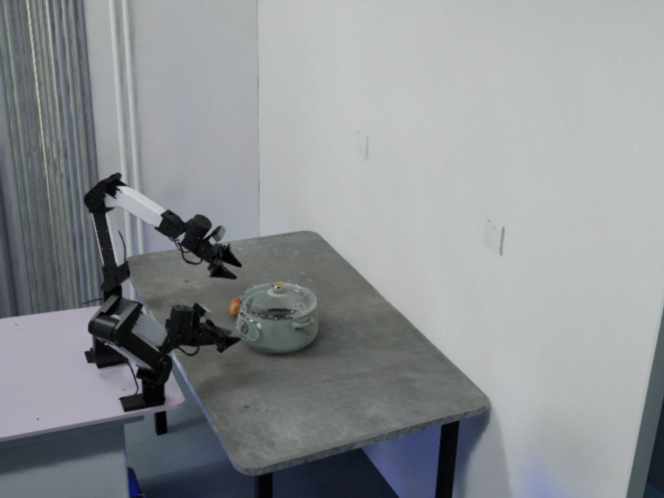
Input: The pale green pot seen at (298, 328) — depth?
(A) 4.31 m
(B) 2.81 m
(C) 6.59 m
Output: B
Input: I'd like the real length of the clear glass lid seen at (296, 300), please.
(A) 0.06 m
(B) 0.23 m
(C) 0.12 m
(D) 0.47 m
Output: B
